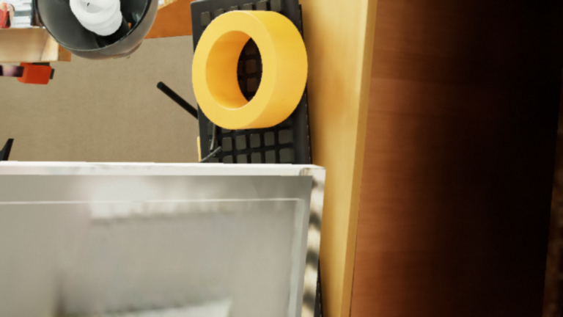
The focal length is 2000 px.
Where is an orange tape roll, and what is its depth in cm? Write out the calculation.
Pixel: (232, 34)
Edges: (249, 11), (249, 128)
Apparent size = 128 − 11 = 117 px
True size ≈ 11.6 cm
Distance from the camera = focal length × true size / apparent size = 2000 × 11.6 / 117 = 198.3 cm
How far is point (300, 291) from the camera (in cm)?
187.6
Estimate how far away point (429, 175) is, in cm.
211.3
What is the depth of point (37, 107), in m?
3.82
